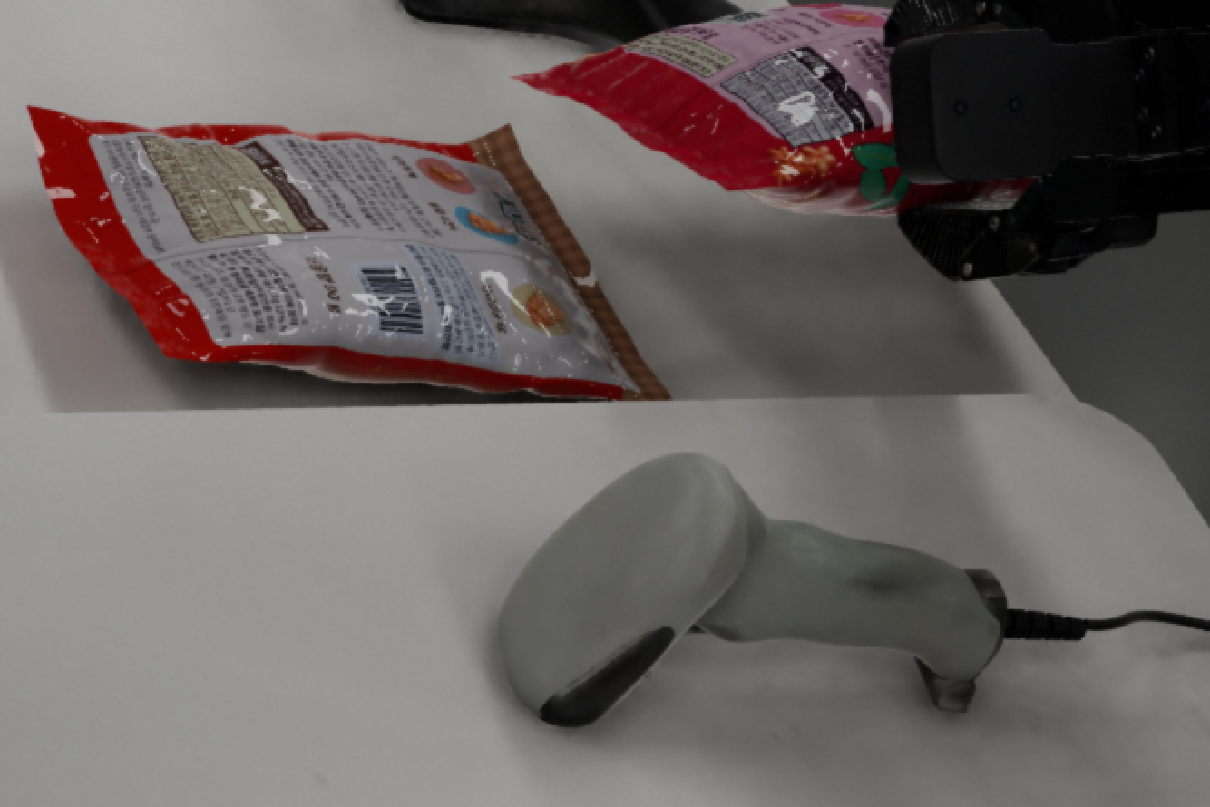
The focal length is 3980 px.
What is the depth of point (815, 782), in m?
1.309
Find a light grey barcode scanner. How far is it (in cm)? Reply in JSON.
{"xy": [690, 543], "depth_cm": 127.0}
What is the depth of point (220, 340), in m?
1.411
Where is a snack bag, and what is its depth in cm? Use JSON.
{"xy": [216, 262], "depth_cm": 145.0}
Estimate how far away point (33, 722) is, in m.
1.237
